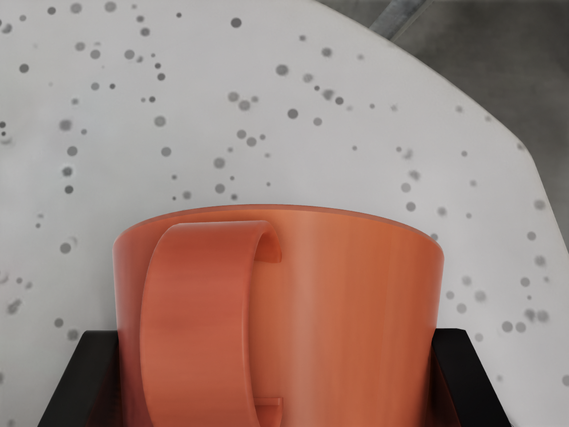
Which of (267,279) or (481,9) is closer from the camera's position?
(267,279)

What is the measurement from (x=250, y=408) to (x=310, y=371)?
0.020 metres

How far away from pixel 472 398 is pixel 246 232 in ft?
0.137

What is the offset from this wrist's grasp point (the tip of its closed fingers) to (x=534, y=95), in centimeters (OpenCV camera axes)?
(30.2, -17.0, 65.2)

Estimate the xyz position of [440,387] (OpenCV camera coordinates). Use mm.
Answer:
(23, 26, 94)

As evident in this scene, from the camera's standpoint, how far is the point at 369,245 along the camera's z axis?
0.294 ft

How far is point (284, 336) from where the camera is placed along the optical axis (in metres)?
0.084

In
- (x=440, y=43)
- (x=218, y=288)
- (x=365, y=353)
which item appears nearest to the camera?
(x=218, y=288)

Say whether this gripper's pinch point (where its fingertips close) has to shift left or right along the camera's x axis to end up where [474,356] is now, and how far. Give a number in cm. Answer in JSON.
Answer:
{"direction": "right", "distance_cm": 3.0}

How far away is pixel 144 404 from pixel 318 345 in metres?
0.027

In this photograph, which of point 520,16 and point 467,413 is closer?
point 467,413

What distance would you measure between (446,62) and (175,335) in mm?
764

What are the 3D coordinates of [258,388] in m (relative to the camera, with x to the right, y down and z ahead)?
(-0.003, 0.023, 0.083)

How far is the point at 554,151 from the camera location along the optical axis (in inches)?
29.62

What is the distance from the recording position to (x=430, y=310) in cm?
9.9

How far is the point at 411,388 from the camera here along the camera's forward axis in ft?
0.304

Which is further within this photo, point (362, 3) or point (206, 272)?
point (362, 3)

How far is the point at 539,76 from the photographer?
770mm

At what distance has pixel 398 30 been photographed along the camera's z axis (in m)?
0.658

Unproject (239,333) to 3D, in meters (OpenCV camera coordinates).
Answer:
(-0.005, 0.012, 0.064)

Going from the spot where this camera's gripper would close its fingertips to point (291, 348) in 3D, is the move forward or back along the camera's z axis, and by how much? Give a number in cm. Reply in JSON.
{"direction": "back", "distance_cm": 3.0}

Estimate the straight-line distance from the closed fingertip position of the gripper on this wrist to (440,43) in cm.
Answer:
73.1

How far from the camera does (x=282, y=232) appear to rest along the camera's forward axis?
8.7cm

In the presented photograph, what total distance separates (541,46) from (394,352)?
0.783 m

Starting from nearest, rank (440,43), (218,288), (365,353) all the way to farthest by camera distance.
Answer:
(218,288), (365,353), (440,43)

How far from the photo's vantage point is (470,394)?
89 millimetres
